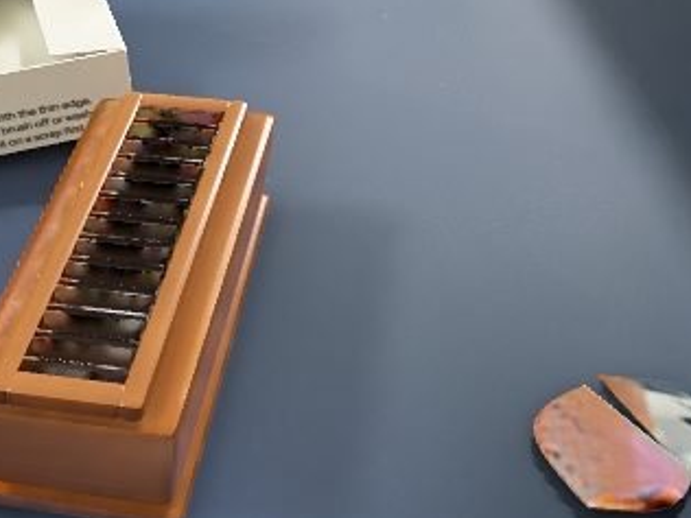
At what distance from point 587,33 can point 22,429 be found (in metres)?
0.369

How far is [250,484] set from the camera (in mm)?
284

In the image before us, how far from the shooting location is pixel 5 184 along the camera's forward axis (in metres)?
0.346

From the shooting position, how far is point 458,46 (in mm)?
444

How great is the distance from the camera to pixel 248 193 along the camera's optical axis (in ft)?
0.916

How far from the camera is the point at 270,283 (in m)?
0.335

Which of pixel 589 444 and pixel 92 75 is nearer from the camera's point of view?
pixel 589 444

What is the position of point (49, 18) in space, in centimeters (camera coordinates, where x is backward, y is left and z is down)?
(-35.6, 13.4, -10.8)

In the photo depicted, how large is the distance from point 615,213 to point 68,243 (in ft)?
0.806

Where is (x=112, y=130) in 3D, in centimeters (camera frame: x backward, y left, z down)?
(-28.3, 8.2, -4.5)

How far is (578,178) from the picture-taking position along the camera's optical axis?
1.294 ft

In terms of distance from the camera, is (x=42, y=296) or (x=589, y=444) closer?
(x=42, y=296)

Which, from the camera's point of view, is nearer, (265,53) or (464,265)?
(464,265)

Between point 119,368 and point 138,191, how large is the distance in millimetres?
70

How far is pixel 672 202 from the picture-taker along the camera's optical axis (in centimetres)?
39.3

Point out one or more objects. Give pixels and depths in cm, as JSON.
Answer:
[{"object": "orange wooden box", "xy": [75, 315], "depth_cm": 23.2}]

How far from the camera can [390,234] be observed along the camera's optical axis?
14.11 inches

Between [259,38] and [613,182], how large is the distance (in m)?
0.190
